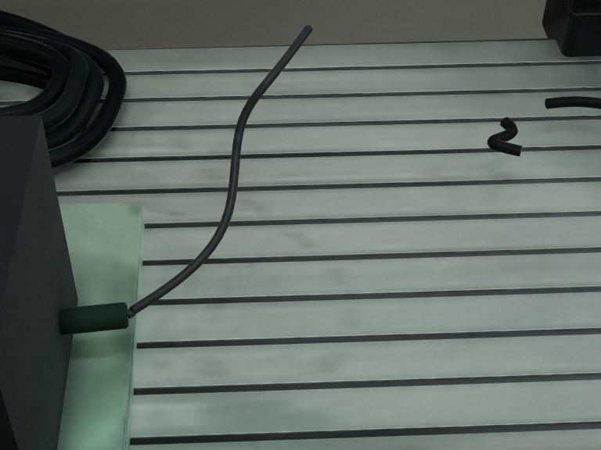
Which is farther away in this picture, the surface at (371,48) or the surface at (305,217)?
surface at (371,48)
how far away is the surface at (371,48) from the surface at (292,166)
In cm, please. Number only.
14
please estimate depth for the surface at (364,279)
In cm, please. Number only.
60
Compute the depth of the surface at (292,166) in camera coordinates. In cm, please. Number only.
67
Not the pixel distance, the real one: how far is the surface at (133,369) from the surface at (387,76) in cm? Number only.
30
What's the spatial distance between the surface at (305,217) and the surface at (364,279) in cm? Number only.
6
